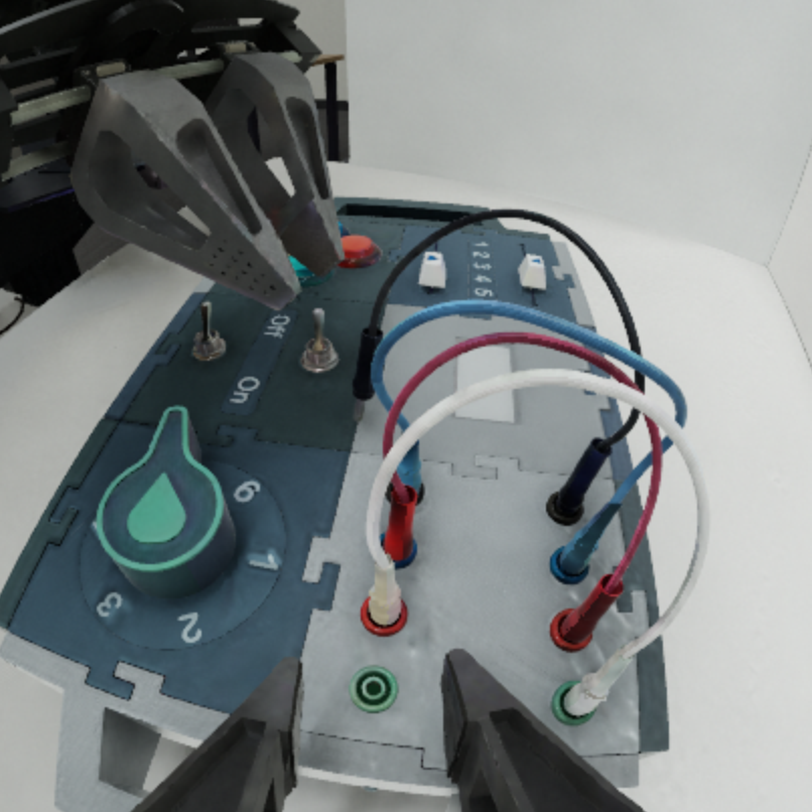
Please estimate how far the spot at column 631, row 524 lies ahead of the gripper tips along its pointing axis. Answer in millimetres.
64
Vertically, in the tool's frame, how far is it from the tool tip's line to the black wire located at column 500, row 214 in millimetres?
up by 85
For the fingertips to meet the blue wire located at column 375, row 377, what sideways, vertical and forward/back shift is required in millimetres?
right by 1, up by 44 and forward by 53
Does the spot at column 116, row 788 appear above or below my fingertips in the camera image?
below
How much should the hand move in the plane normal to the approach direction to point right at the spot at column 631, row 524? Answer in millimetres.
right by 92 and down by 13
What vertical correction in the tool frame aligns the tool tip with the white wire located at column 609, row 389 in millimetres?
up by 59
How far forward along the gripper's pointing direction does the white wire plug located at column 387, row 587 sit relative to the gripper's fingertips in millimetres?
28
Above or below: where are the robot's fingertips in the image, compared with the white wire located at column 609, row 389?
below
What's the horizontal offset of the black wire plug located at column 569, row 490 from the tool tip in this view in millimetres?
right by 65
